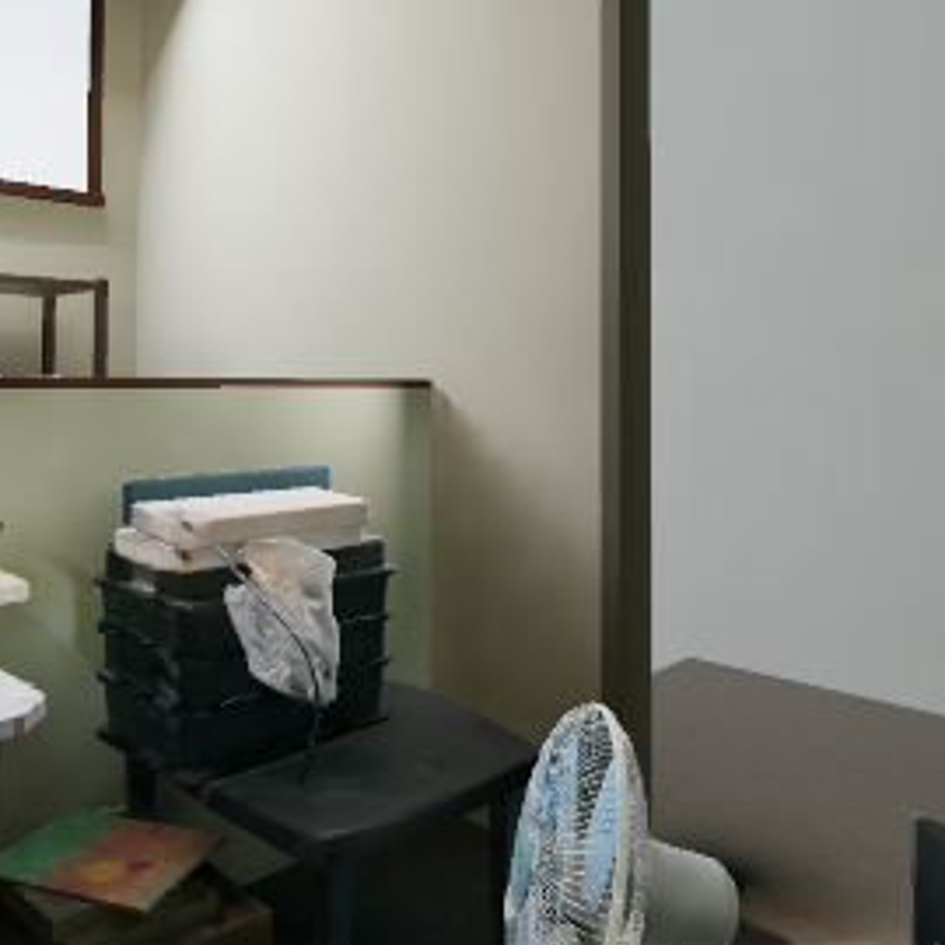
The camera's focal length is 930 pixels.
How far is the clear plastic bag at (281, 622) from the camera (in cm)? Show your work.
True size ≈ 21.7 cm
Opposite edges: (281, 539), (281, 693)
Size in the image = 693 - 539 = 154 px
Distance from the camera = focal length × true size / size in the image = 930 × 21.7 / 154 = 131.0 cm
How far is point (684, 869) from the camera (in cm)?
114.6
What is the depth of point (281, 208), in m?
2.691
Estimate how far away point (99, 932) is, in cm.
119.3
